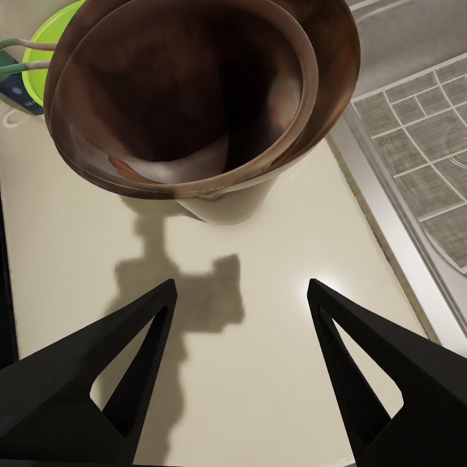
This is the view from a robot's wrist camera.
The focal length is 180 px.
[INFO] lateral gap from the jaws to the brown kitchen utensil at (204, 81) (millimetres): 30 to the left
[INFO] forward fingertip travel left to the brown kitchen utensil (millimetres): 100
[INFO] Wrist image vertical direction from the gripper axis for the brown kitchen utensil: up
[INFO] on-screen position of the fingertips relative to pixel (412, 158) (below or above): below
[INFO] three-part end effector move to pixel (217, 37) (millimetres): 16 to the left / 134 up / 74 forward
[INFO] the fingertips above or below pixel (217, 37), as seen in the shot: below
